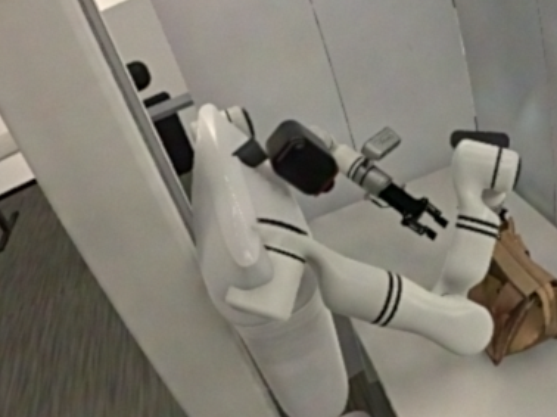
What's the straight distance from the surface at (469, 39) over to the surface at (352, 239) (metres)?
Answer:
0.68 meters
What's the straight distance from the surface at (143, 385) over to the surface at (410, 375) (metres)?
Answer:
1.60 meters
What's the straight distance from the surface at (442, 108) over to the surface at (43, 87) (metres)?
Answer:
1.28 meters
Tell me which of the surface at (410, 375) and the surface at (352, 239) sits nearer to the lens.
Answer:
The surface at (410, 375)
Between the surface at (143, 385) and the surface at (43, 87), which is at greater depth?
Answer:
The surface at (143, 385)
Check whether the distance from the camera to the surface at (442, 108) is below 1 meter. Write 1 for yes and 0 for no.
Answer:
0
